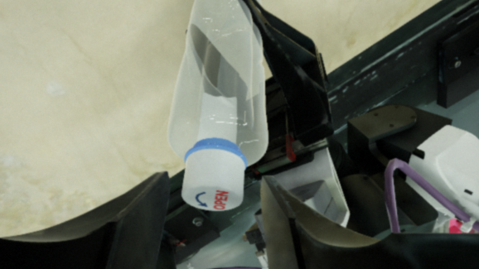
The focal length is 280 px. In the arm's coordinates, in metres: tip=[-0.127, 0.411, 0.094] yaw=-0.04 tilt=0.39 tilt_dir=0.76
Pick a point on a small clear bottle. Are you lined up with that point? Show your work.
Small clear bottle: pixel (215, 117)
Going straight down, the gripper lands at: (196, 125)
Offset right in the picture ~ 0.003 m
Offset up in the picture ~ 0.030 m
Picture right, in the arm's axes = (cos(yaw), sin(yaw)) = (cos(-0.04), sin(-0.04)) = (0.999, -0.040)
Picture up, in the arm's axes = (-sin(yaw), cos(yaw)) = (0.040, 0.999)
Move = offset right * picture right + offset up * picture up = 0.003 * (0.999, -0.040) + 0.030 * (0.040, 0.999) = (0.004, 0.030) m
New position = tip + move = (-0.127, 0.411) + (0.004, 0.030) = (-0.123, 0.441) m
Distance to move = sqrt(0.004**2 + 0.030**2) = 0.030 m
Lined up (within 0.02 m)? 0.030 >= 0.02, so no
